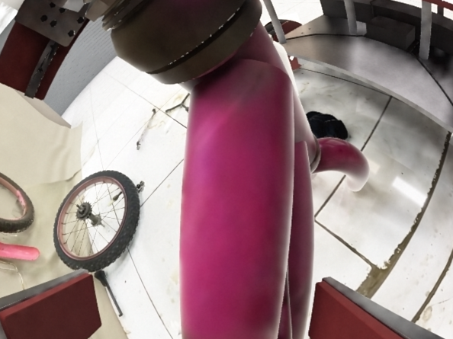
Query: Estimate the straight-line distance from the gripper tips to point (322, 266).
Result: Measured from the fingertips, point (322, 266) is 33.6 centimetres away.
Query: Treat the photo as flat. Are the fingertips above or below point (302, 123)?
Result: In the photo, the fingertips are below point (302, 123).
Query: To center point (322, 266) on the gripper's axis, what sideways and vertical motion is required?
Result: The in-plane displacement from the gripper axis to point (322, 266) amounts to 18.5 centimetres right and 8.3 centimetres down.
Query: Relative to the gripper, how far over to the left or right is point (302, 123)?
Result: The left/right gap between the gripper fingers and point (302, 123) measures 4.8 centimetres right.
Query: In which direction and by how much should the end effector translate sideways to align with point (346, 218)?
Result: The sideways correction needed to align the end effector with point (346, 218) is 24.1 centimetres right.
